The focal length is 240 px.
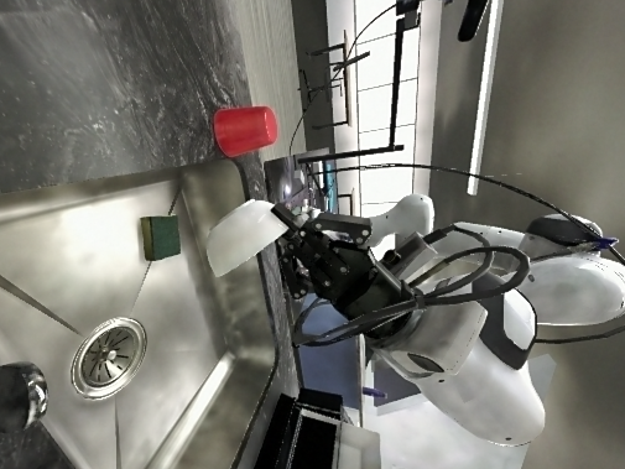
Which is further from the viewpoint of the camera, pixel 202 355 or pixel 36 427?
pixel 202 355

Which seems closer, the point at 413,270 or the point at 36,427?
the point at 36,427

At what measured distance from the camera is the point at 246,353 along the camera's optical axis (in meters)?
0.64

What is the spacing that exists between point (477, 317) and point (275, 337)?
50.4cm

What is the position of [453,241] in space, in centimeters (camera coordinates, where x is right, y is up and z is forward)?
(37.8, -2.4, 74.0)

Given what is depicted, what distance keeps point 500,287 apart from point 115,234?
0.46 meters

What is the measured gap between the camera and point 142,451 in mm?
368

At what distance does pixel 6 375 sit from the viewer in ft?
0.26

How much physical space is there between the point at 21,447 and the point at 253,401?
0.46 m

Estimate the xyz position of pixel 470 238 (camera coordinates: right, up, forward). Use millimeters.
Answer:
(409, -13, 717)

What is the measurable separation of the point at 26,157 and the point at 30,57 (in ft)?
0.25

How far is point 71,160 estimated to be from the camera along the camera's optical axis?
0.17 m

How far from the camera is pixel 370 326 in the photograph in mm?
206

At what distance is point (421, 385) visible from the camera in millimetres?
270

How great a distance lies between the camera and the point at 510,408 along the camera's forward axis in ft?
0.84

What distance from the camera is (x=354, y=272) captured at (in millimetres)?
267

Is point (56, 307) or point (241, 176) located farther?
point (241, 176)
